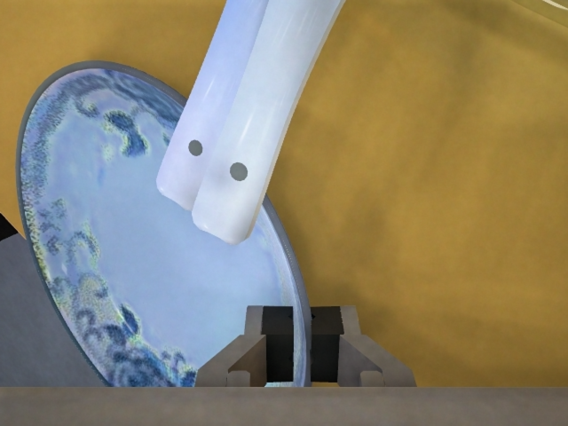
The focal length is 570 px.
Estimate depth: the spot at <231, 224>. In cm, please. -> 13.3 centimeters
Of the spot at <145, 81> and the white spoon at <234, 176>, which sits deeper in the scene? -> the spot at <145, 81>
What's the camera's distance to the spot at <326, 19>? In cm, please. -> 11.3 centimeters
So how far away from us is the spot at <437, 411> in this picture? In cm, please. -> 12.3 centimeters
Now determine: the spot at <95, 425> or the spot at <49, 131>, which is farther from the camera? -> the spot at <49, 131>
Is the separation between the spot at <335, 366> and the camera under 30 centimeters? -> yes
